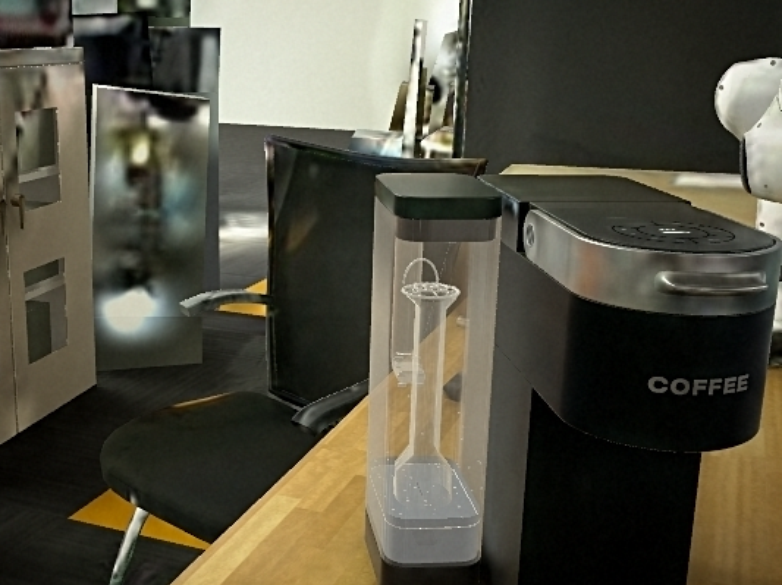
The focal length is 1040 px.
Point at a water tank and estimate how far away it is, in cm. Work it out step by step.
Position in the image: (443, 512)
Edges: (426, 567), (437, 220)
Span in pixels = sqrt((437 - 426)**2 + (567 - 220)**2) = 347 px
True span ~ 26.1 cm
Distance = focal length * true span / span in pixels = 1040 * 26.1 / 347 = 78.2 cm
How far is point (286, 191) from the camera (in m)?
2.02
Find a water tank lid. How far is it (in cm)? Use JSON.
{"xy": [440, 200], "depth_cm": 70.6}
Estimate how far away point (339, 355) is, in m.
1.85
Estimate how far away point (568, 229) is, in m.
0.61
